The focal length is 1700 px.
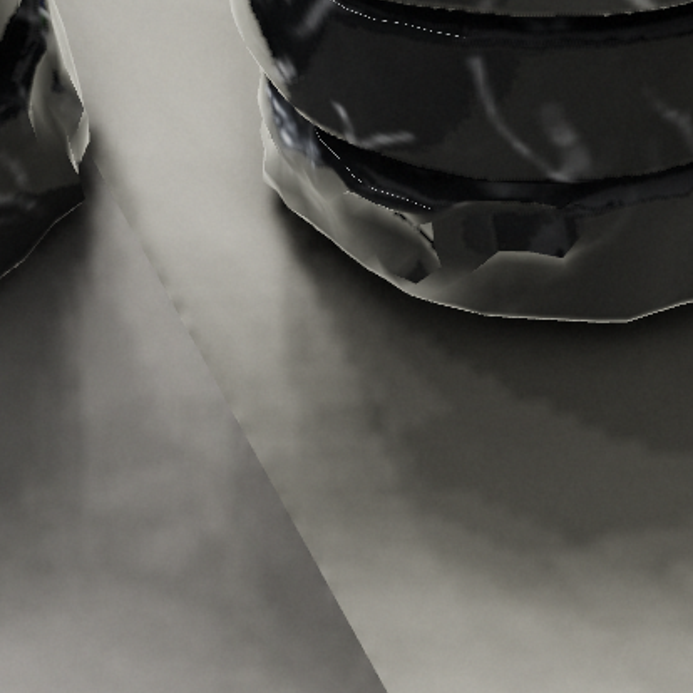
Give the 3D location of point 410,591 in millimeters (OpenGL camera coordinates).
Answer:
(7, -25, -174)

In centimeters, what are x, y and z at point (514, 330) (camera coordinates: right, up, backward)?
(1.9, 0.2, -19.5)

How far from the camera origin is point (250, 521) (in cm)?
18.1

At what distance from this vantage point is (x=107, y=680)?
16.9 centimetres

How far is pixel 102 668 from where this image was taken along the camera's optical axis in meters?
0.170

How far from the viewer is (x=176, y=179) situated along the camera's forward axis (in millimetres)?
219

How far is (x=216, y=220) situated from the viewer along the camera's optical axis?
21.3 centimetres

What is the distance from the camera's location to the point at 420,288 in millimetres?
192

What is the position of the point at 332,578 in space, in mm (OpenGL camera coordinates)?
(-1, -24, -176)

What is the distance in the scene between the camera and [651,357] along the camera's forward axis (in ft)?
0.620

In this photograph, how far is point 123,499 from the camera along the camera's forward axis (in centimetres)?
18.5

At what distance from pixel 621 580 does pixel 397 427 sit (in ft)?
0.104

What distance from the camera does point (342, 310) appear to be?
200 mm
